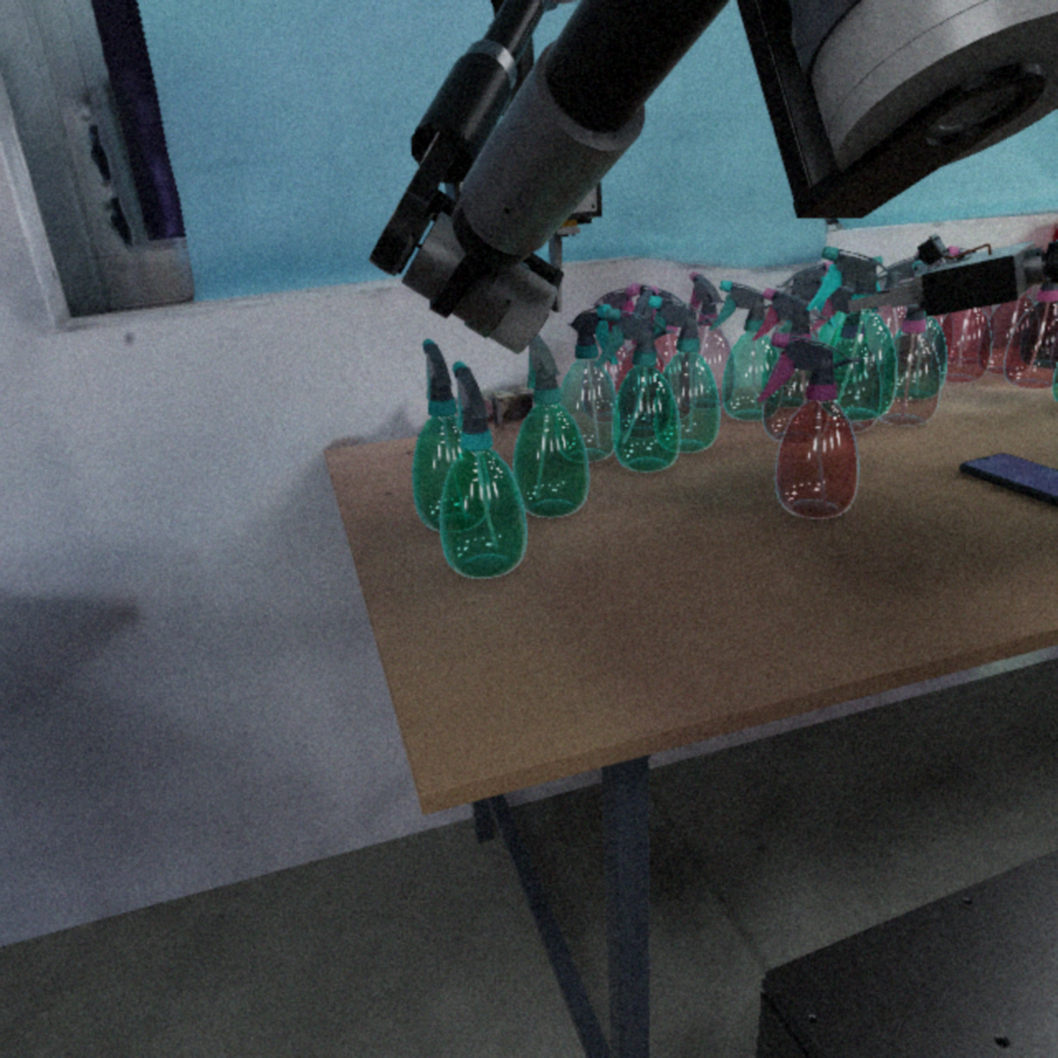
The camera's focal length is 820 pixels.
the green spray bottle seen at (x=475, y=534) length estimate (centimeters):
12.4
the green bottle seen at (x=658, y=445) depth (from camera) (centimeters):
101.4
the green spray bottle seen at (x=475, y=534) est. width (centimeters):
8.2
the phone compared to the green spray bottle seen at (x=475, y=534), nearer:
green spray bottle
